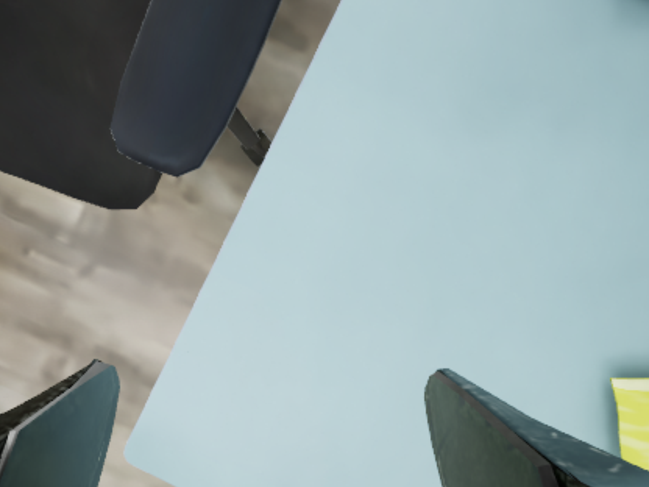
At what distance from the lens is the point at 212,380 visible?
323 millimetres

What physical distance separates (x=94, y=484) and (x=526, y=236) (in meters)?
0.26

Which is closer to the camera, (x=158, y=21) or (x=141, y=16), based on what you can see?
(x=158, y=21)

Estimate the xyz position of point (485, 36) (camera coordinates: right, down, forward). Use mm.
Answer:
(80, -104, 299)

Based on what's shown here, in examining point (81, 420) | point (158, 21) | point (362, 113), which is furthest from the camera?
point (158, 21)

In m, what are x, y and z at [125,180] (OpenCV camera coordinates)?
(-0.224, -0.071, 0.604)

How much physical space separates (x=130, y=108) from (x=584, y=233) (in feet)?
1.03

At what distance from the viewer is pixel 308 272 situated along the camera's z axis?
0.32 m

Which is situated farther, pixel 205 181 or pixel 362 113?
pixel 205 181

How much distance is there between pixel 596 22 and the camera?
0.984 feet

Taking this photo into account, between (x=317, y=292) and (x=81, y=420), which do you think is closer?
(x=81, y=420)

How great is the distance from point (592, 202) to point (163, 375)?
0.26 metres

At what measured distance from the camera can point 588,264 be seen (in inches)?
12.57

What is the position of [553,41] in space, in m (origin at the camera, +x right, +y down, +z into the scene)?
(0.113, -0.101, 0.301)

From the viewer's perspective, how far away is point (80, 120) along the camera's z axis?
1.925 ft

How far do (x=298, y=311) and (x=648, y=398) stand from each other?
0.624 ft

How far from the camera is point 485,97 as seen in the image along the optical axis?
11.95 inches

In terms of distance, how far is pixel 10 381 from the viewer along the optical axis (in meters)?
1.10

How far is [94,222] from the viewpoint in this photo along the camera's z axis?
3.458ft

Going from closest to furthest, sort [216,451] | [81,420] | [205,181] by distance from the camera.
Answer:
[81,420]
[216,451]
[205,181]

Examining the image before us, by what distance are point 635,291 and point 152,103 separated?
33.5 cm

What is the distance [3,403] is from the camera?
1.11 meters

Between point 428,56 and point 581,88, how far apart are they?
0.259ft
